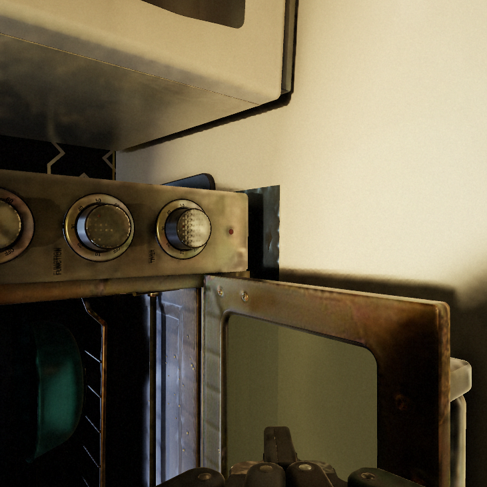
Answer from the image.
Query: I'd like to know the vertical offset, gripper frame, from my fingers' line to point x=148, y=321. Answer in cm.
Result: 2.9 cm up.
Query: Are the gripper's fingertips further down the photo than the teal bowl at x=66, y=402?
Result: Yes.
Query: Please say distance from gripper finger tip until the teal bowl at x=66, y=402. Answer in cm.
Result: Approximately 20.8 cm.
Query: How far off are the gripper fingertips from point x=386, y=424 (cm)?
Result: Approximately 6.1 cm.
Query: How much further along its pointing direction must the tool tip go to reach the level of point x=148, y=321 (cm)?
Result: Approximately 25.2 cm.
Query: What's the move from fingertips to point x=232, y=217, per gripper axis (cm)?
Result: 2.8 cm to the left, 12.5 cm up and 14.7 cm forward.
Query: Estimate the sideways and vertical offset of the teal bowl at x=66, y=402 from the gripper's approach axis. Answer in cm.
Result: 15.5 cm to the left and 2.1 cm down.
